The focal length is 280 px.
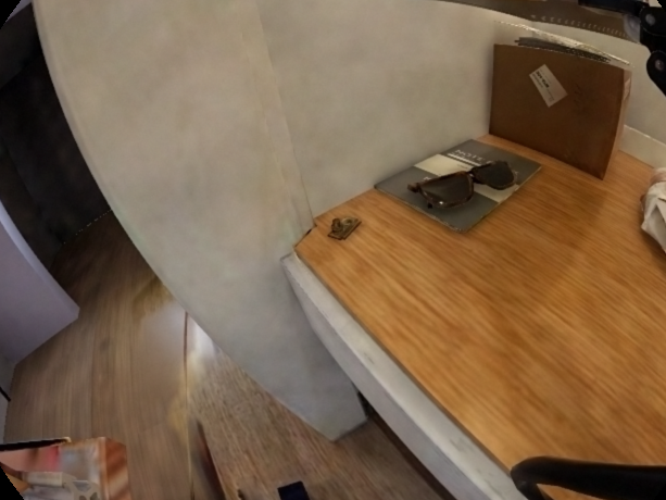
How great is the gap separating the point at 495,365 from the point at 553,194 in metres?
0.24

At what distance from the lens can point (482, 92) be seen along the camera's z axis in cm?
35.5

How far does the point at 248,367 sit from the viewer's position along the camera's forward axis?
13.45 inches

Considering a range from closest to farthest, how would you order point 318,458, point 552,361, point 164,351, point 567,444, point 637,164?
1. point 567,444
2. point 552,361
3. point 637,164
4. point 318,458
5. point 164,351

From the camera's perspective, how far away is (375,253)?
243 millimetres

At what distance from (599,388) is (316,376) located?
0.41 m

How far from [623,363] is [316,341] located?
1.199 feet

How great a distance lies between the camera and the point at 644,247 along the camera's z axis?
16.0 cm

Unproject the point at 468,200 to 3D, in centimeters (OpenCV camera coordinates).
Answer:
(13.6, -5.0, 25.3)

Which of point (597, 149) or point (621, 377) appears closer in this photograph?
point (621, 377)

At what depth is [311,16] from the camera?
0.19m

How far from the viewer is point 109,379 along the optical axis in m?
0.99

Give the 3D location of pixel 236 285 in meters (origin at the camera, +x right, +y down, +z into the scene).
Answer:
(-0.097, 0.035, 0.266)

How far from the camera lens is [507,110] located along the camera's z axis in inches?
13.59

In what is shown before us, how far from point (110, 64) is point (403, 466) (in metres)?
0.98

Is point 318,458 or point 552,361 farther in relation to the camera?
point 318,458

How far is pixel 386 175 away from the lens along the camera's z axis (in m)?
0.33
